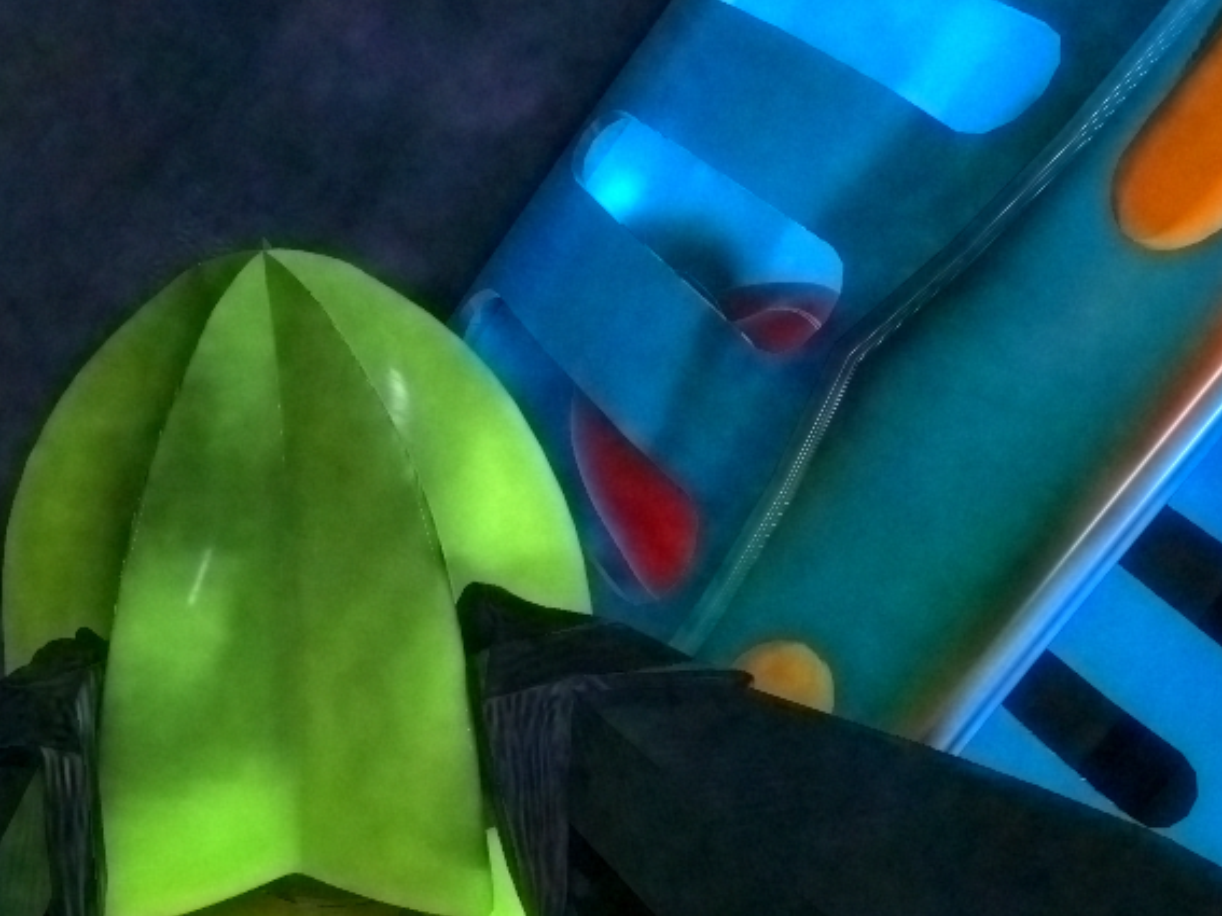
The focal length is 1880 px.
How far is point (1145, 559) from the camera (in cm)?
43.2
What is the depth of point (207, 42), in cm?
24.4
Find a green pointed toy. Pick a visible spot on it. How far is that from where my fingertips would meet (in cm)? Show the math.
Where the fingertips would meet: at (278, 640), depth ≈ 14.7 cm
Green pointed toy: at (207, 453), depth ≈ 13.0 cm
Forward = object depth - fingertip depth = 13.0 - 14.7 = -1.7 cm
Right of the fingertips ≈ -0.4 cm
Down from the fingertips ≈ -1.4 cm
Distance = √(forward² + right² + down²) = √((-1.7)² + (-0.4)² + (-1.4)²) = 2.2 cm
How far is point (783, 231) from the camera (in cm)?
31.1
